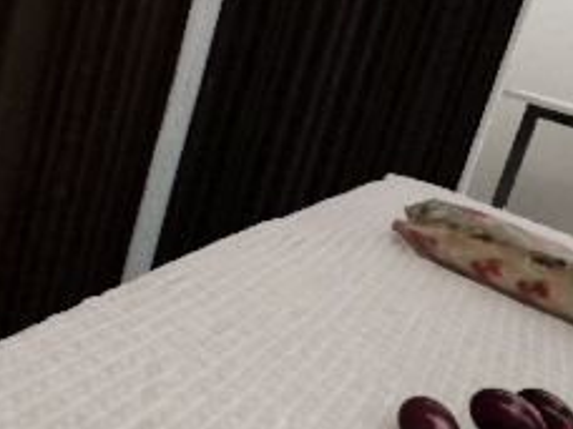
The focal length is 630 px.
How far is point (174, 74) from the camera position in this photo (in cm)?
68.3

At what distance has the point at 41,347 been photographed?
0.22 m

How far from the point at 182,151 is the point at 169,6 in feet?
0.60

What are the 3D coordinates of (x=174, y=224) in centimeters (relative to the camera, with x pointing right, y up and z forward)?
(-14.0, -0.9, 77.2)

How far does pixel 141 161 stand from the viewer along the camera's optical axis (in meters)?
0.69

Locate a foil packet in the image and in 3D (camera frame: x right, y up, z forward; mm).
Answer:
[498,249], at (129, -18, 420)

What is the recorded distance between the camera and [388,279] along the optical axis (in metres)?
0.39

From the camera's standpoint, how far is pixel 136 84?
24.15 inches

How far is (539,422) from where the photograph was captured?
0.726 feet

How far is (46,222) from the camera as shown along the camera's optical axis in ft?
1.84

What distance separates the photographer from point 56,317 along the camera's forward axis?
0.24 metres

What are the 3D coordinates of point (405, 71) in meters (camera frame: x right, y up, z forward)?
(0.157, 0.197, 0.859)
